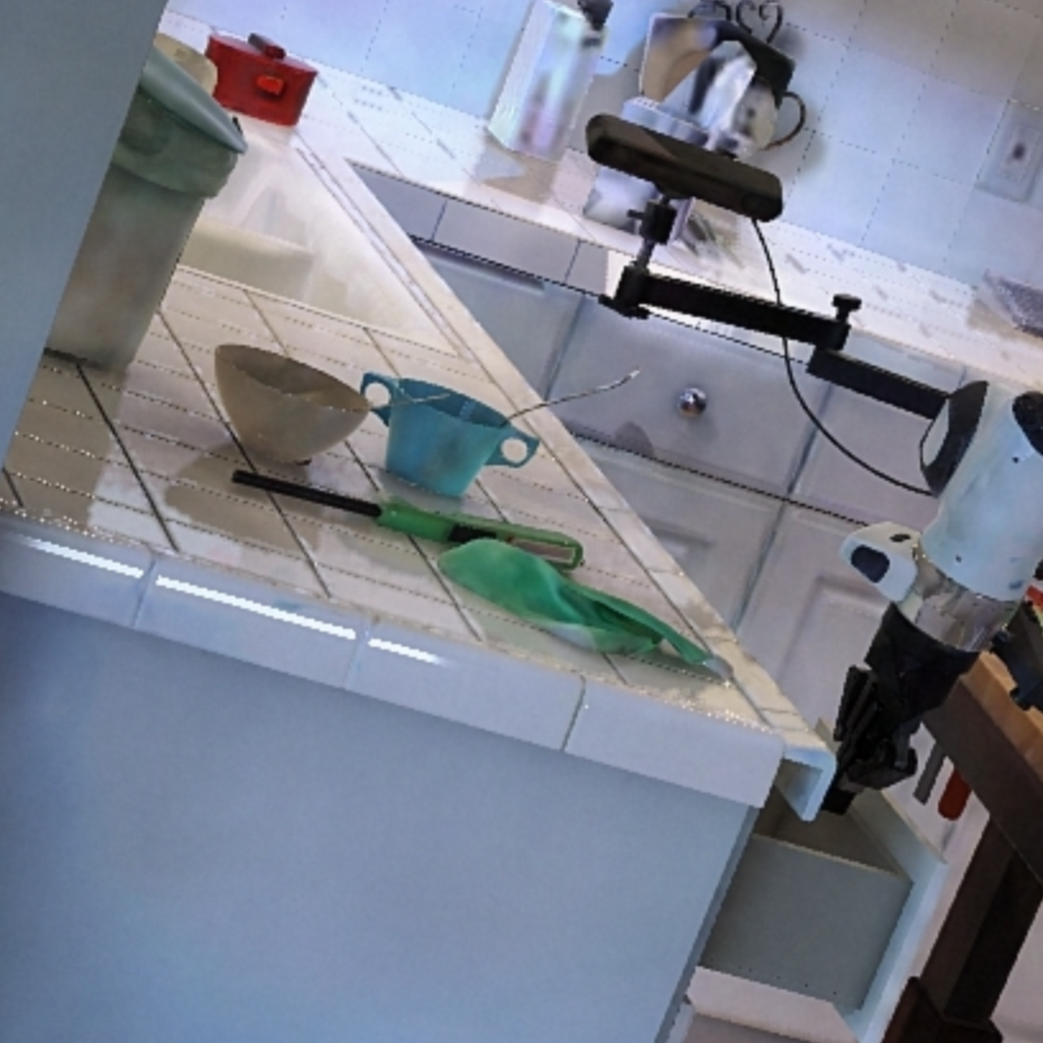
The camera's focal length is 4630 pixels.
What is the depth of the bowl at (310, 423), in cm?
342.4
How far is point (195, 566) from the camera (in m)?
3.079
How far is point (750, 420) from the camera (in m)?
5.068
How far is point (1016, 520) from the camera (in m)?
3.301
